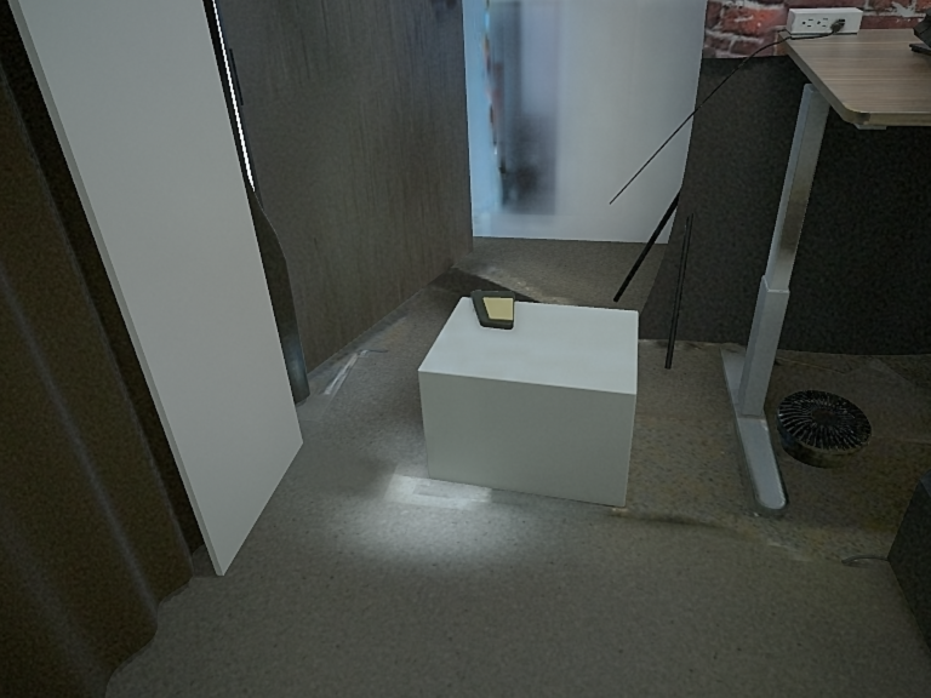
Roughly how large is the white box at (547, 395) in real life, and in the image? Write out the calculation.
Physical size ≈ 45.7 cm
Opposite edges: (418, 378), (635, 408)
Apparent size = √((635 − 418)² + (408 − 378)²) = 219 px
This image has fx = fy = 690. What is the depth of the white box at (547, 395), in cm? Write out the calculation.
Distance from the camera = focal length × physical size / apparent size = 690 × 45.7 / 219 = 144.0 cm
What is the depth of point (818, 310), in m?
1.956
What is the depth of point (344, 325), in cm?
214.1
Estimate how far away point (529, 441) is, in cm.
151.4
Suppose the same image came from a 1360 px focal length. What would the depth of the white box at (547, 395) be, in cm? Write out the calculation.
Distance from the camera = focal length × physical size / apparent size = 1360 × 45.7 / 219 = 283.8 cm
